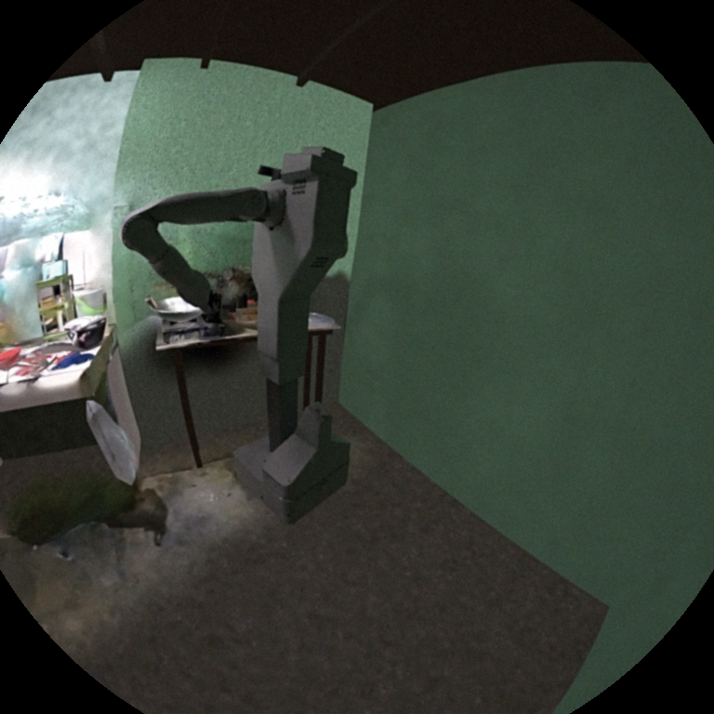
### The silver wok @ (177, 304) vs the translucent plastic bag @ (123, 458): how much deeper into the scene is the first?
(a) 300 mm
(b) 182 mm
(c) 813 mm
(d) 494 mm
(d) 494 mm

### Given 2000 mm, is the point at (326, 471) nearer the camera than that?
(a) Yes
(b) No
(a) Yes

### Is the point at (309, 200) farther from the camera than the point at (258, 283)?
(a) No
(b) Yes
(a) No

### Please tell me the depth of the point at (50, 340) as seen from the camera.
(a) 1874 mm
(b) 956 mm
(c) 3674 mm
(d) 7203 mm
(b) 956 mm

